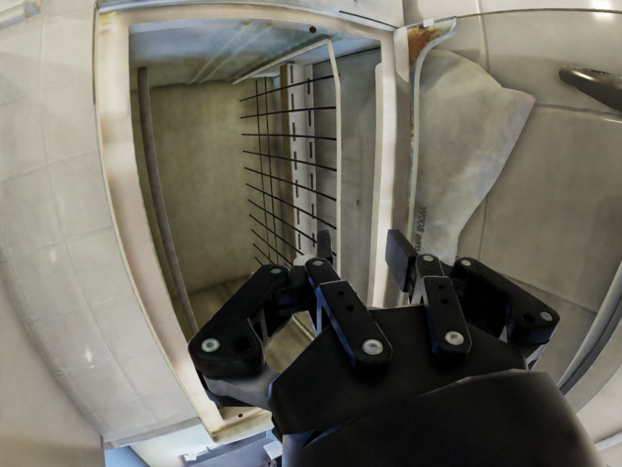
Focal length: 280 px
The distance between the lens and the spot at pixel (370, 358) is 6.8 cm.
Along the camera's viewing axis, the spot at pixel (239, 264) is 37.8 cm out.
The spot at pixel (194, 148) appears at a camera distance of 29.6 cm.
